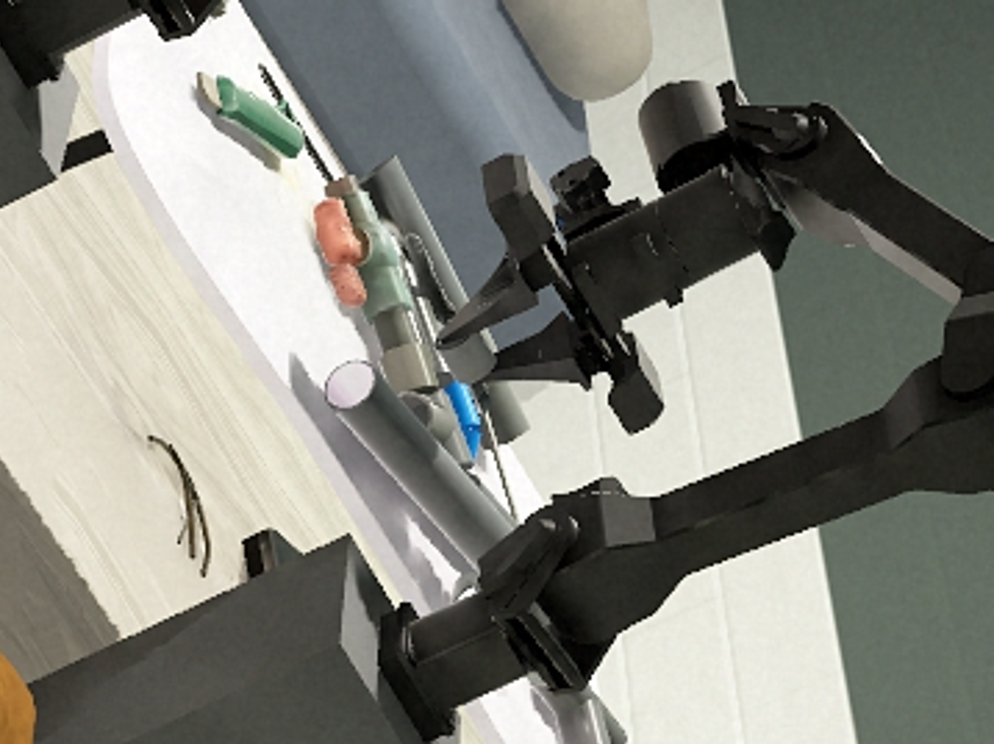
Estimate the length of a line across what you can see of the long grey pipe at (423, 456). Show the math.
Real size ~ 3.3 cm
Endpoints: (397, 479), (438, 444)
Size in the image = sqrt((438 - 397)**2 + (479 - 444)**2) = 54 px
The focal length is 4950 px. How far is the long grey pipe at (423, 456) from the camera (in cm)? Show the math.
Depth = focal length * real size / size in the image = 4950 * 3.3 / 54 = 302.5 cm
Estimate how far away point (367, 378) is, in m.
3.023
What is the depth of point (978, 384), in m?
2.755
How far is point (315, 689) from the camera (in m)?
2.821
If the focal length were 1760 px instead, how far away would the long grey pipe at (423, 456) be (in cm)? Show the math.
Depth = focal length * real size / size in the image = 1760 * 3.3 / 54 = 107.6 cm
